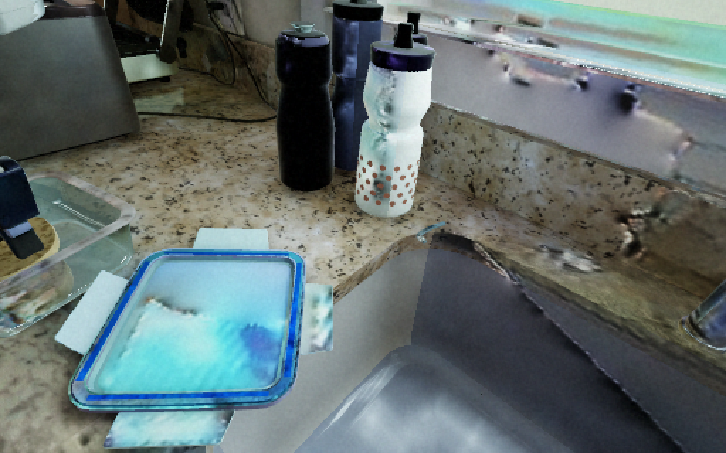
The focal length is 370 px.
<question>Depth-wise, which is further back, the point at (20, 153) or the black bottle at pixel (311, 68)?</question>
<answer>point at (20, 153)</answer>
<question>Depth-wise, the point at (384, 109) or the point at (29, 198): which comes first?</question>
<answer>point at (29, 198)</answer>
<question>Depth-wise, how much farther is the point at (128, 40) than the point at (87, 96)? (Unit: centimeters)</question>
<answer>25.0</answer>
<question>distance camera the dotted white bottle at pixel (392, 123)
(Unit: centimeters)</question>
<answer>42.8</answer>
<question>How far is the point at (281, 171) from me, looking through this camera? (Unit: centimeters)</question>
<answer>53.9</answer>
<question>How far is the point at (355, 46) from where the picture was taken? (Unit: centimeters)</question>
<answer>48.6</answer>
<question>Between the point at (87, 96) and the dotted white bottle at pixel (392, 123), what's the distance? (Unit: centimeters)</question>
<answer>47.8</answer>
